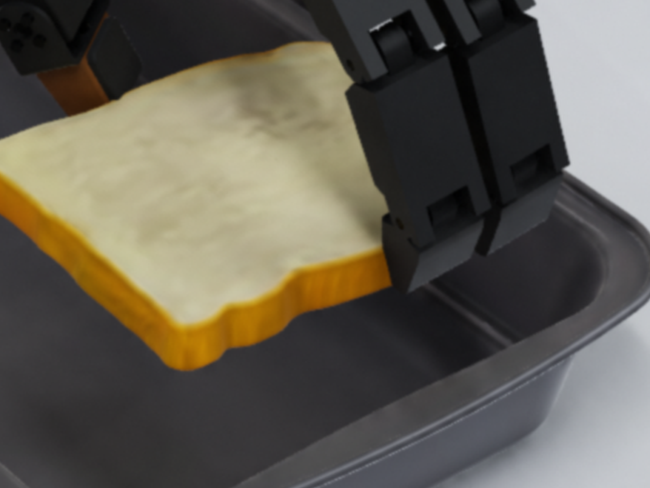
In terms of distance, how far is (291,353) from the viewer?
3.998ft

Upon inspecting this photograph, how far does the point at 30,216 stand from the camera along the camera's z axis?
3.539ft

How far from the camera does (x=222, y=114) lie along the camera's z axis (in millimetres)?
1113

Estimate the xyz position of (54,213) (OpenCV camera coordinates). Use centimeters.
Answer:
(-7.9, -0.9, 107.1)

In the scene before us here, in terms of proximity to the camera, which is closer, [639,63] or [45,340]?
[45,340]

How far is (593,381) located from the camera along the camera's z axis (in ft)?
3.983

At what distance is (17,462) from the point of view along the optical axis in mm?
1170

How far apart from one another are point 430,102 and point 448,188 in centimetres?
2.7

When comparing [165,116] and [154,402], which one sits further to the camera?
[154,402]

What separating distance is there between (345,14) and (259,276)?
8.7 cm

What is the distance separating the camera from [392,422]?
3.614ft

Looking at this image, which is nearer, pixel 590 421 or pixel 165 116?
pixel 165 116

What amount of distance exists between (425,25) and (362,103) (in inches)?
1.13

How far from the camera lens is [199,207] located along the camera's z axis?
1.074m

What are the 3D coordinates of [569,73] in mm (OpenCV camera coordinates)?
(91, -64, 1362)

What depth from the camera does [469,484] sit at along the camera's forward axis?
117.0cm

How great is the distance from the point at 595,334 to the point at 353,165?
0.100m

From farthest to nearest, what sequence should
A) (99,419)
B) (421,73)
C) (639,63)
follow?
1. (639,63)
2. (99,419)
3. (421,73)

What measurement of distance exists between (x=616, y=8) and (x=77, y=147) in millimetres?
359

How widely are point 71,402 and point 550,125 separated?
22.2cm

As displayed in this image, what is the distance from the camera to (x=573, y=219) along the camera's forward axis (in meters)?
1.189

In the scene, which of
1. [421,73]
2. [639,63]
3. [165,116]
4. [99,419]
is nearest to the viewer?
[421,73]

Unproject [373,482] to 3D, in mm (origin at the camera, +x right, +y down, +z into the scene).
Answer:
(15, 74, 1135)
